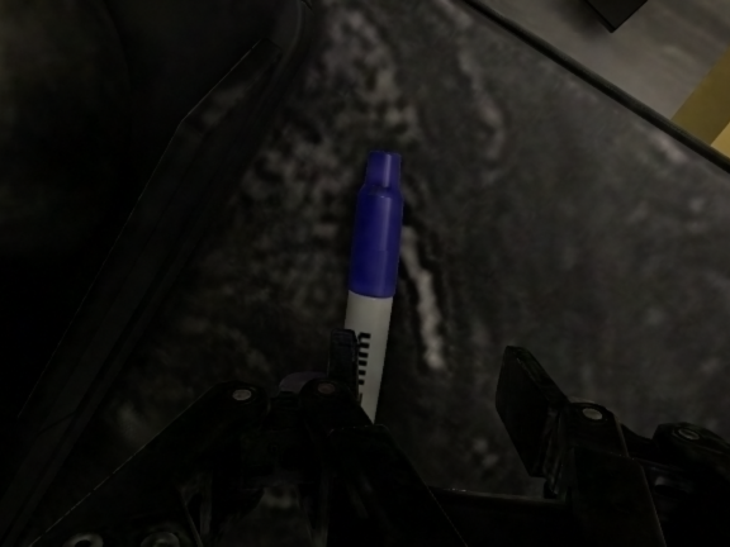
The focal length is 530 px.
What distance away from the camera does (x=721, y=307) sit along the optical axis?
0.217 metres

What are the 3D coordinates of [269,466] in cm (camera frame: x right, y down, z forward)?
(-2.1, 4.3, 11.5)

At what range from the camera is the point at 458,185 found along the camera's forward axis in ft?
0.744

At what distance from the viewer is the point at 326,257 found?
0.793 feet

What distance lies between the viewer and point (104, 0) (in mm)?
221

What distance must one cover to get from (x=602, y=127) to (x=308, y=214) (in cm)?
12.6

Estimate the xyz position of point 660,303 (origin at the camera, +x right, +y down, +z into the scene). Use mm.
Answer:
(119, 12, 221)

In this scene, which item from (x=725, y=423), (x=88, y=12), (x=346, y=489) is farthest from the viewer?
(x=725, y=423)

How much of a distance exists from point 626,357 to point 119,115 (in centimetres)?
23.4

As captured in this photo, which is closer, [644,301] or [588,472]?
[588,472]

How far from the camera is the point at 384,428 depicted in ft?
0.330

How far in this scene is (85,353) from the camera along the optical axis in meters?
0.224

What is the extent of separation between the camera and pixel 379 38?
0.223 meters

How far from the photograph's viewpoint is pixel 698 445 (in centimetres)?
11.6

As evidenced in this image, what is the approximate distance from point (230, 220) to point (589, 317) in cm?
16.4

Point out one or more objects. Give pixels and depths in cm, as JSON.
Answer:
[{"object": "marker", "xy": [383, 242], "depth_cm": 21.6}]

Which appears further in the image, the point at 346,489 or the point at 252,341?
the point at 252,341

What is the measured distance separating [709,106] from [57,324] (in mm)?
373
